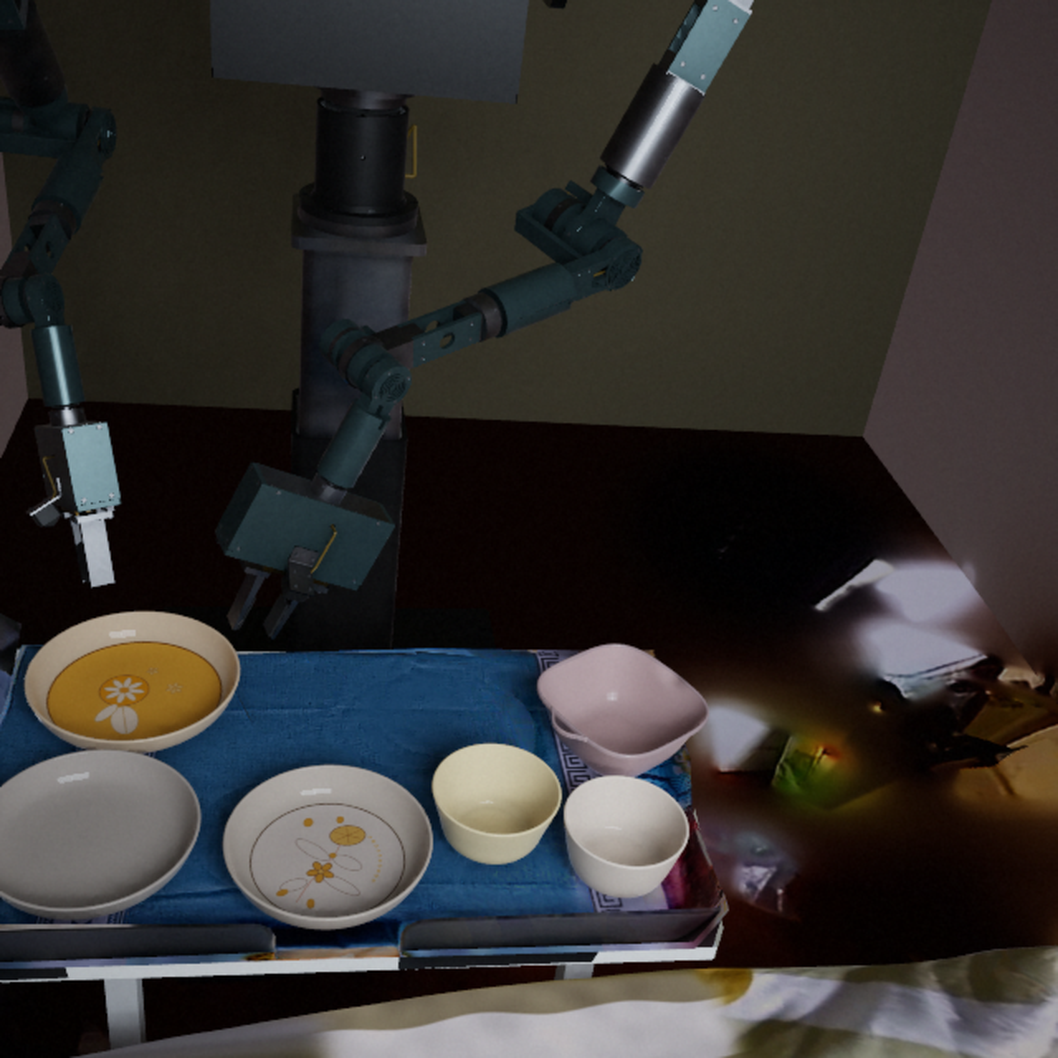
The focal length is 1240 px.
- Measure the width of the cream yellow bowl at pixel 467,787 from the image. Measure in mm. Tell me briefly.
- Something like 117 millimeters.
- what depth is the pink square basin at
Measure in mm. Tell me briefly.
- Estimated at 1333 millimeters.
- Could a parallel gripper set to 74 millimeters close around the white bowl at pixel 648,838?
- no
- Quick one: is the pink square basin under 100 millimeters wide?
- no
